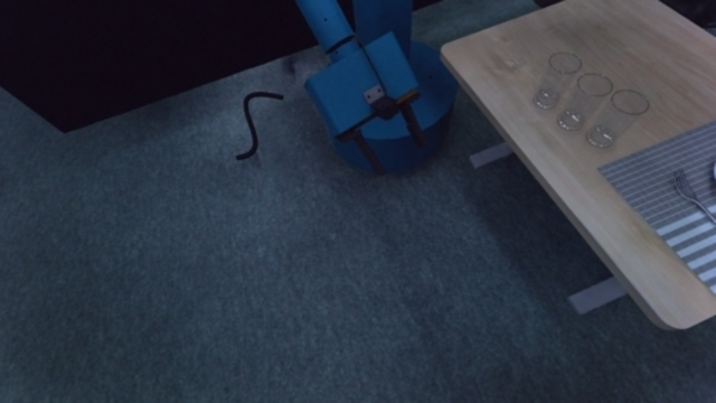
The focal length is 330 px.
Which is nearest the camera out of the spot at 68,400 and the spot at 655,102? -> I'd say the spot at 655,102.
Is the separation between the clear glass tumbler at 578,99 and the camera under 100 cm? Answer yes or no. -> yes
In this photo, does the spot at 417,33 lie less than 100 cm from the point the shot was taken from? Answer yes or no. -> no
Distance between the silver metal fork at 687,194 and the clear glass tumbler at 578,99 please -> Estimated: 27.0 cm.
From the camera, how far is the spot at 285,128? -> Somewhere near 162.5 cm.
